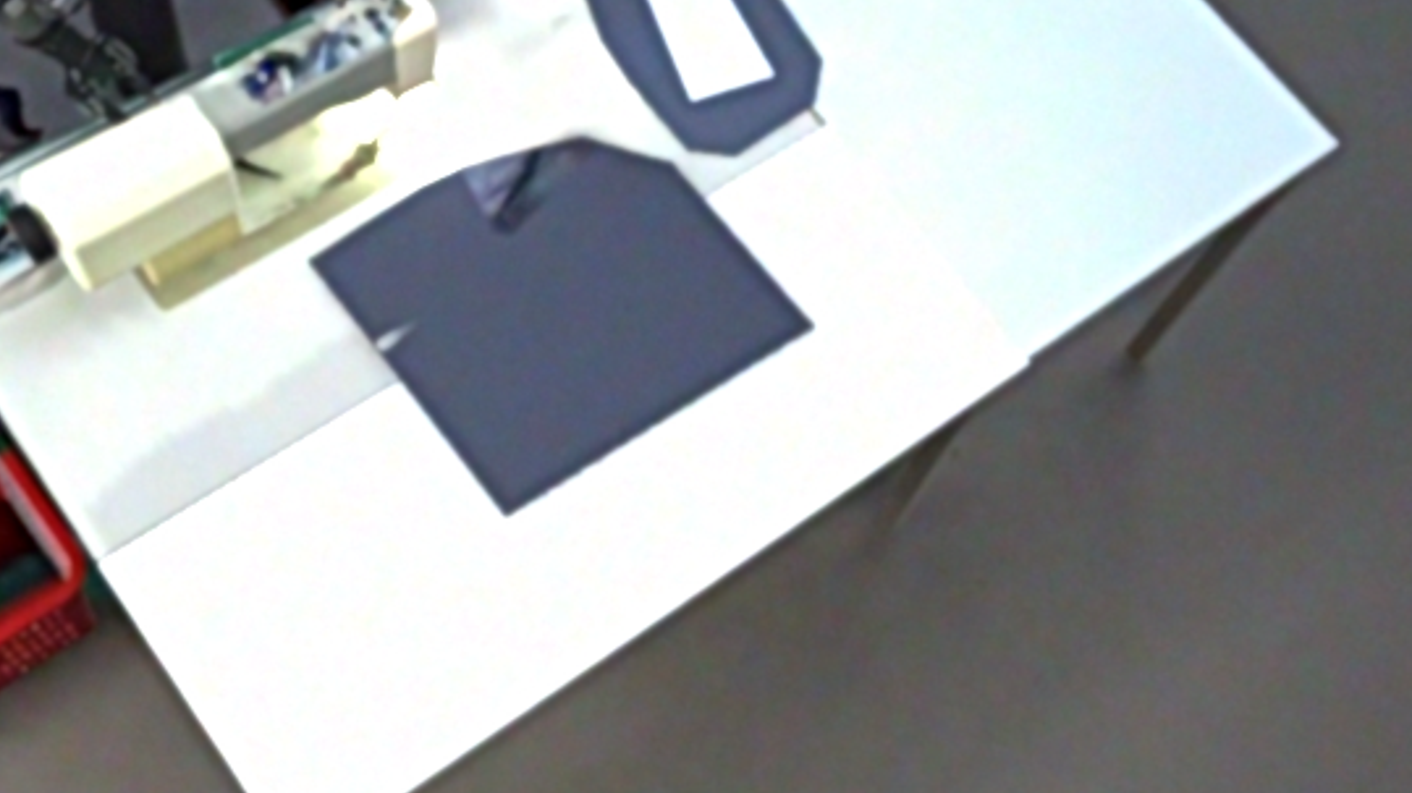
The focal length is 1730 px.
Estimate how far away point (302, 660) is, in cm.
201.9
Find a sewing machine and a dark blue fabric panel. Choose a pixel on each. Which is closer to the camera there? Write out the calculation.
Sewing machine: at (336, 87), depth ≈ 209.6 cm
Dark blue fabric panel: at (648, 53), depth ≈ 238.9 cm
Comparison: 209.6 < 238.9
Closer: sewing machine
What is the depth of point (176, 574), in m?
2.041
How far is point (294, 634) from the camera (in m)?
2.030
